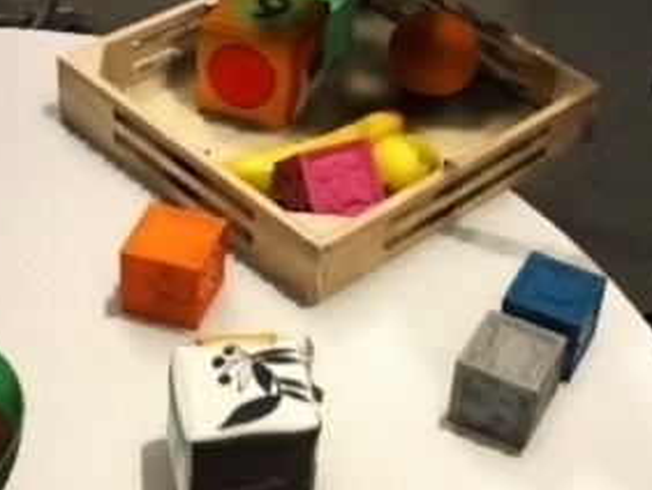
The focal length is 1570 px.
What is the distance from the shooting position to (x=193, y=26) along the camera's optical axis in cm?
125.3

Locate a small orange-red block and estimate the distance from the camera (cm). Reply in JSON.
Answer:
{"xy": [172, 239], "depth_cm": 102.8}

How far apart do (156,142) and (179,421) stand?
1.021 feet

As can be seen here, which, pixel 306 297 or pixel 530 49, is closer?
pixel 306 297

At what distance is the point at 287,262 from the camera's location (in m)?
1.065

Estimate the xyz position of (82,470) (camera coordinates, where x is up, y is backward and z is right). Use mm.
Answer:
(-132, -946, -142)

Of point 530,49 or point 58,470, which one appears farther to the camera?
point 530,49

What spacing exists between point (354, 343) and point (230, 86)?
0.255 m

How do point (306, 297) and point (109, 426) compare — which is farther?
point (306, 297)

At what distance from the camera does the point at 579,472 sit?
964 mm

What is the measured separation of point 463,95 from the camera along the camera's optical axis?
4.125 ft

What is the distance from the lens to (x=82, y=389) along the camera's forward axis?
3.267 ft

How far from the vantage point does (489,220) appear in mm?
1146

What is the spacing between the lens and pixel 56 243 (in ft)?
3.602

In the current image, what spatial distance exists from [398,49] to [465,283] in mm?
223

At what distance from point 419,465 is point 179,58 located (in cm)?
44.5

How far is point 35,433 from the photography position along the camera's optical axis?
3.171 ft

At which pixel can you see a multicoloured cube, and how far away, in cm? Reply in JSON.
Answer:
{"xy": [269, 70], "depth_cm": 117.2}

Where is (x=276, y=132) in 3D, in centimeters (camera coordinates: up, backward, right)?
(8.5, -120.3, -3.8)
